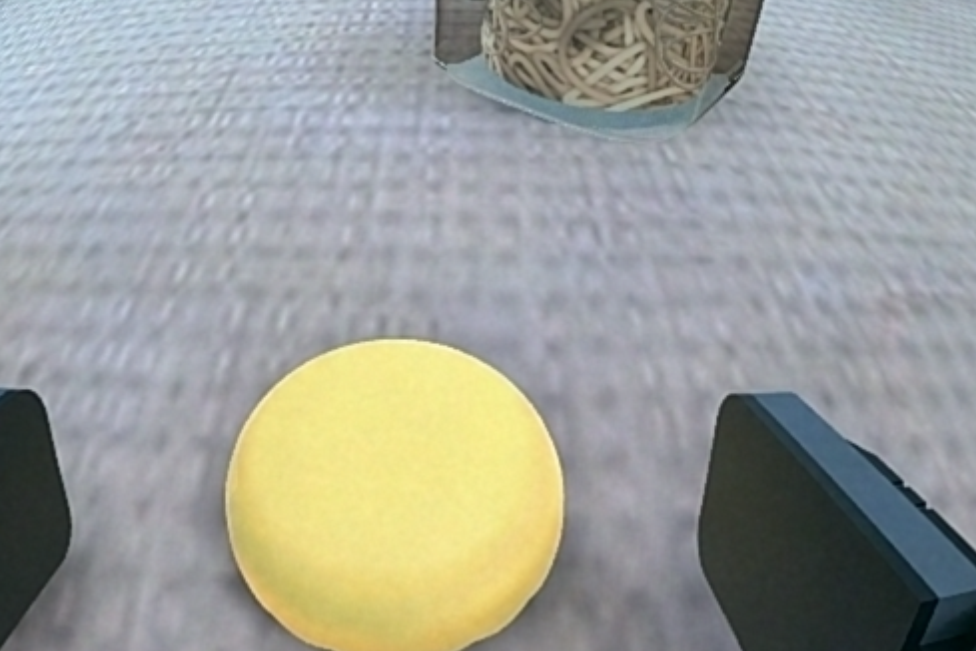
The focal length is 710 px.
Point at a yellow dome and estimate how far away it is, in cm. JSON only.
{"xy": [352, 462], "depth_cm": 8.4}
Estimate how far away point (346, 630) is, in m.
0.078
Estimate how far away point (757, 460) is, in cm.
6.1
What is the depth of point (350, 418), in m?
0.089
